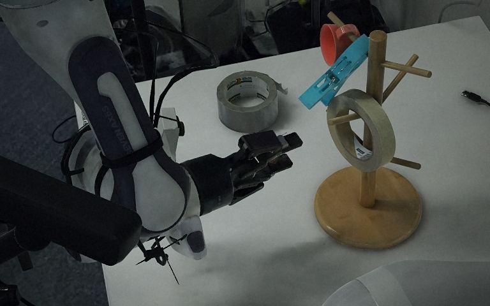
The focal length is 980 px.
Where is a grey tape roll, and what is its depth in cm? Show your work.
Position in the image: (252, 83)
Edges: (217, 87), (277, 115)
Size in the image = √((277 - 217)² + (115 - 87)²) = 66 px
Physical size ≈ 11.2 cm
Distance from the camera = focal length × physical size / size in the image = 980 × 11.2 / 66 = 166.3 cm
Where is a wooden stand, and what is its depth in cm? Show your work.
Position in the image: (385, 220)
Edges: (313, 206), (421, 209)
Size in the image = √((421 - 313)² + (209 - 206)²) = 108 px
Physical size ≈ 16.3 cm
Distance from the camera = focal length × physical size / size in the image = 980 × 16.3 / 108 = 147.9 cm
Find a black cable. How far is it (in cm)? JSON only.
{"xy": [475, 96], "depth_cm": 164.8}
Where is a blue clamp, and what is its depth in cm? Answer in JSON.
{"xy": [326, 92], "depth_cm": 129.3}
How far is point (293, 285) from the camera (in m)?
1.42
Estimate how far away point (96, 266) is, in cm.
237.6
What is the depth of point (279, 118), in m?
1.65
